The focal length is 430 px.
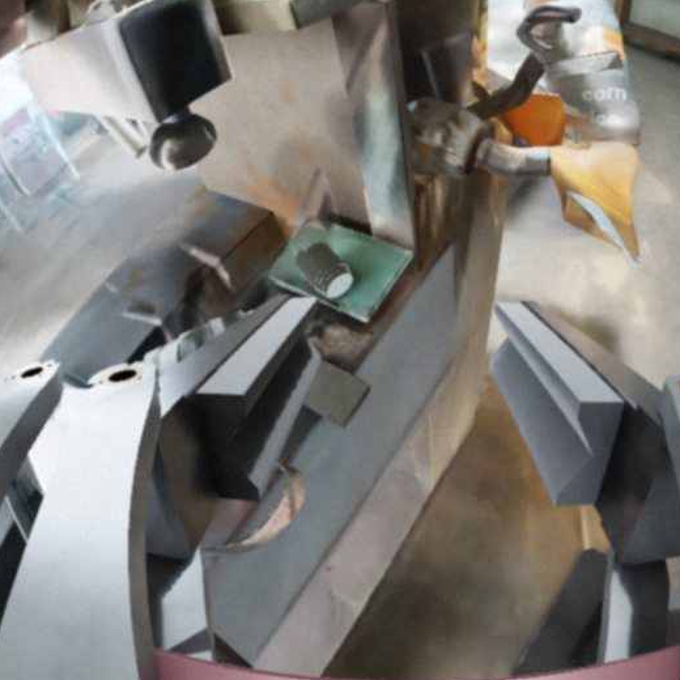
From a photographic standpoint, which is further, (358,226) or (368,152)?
(358,226)

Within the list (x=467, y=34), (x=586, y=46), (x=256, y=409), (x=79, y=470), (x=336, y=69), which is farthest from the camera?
(x=586, y=46)

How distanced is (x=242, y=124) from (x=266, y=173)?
0.204 ft

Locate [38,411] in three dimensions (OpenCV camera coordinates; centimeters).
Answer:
(-3.9, 0.8, 4.6)

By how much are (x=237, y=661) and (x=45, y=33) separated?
1.474 feet

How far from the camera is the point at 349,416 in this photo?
1.043 feet

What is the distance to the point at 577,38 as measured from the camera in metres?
0.530

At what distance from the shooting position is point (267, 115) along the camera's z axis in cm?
36.5

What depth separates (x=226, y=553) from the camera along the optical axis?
281 mm

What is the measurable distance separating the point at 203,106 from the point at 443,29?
0.257 m

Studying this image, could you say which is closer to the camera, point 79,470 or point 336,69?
point 79,470

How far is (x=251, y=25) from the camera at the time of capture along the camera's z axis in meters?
0.179

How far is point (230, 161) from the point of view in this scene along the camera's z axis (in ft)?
1.530

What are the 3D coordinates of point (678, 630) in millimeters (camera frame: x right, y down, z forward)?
(550, 480, 438)

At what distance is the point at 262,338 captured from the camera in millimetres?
84

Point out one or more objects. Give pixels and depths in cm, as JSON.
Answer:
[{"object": "small grey cylinder", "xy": [331, 270], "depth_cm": 35.0}, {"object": "workshop machine", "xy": [272, 51], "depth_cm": 29.6}, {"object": "orange bag", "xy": [591, 179], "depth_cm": 42.1}]

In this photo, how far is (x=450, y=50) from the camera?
34.5 cm
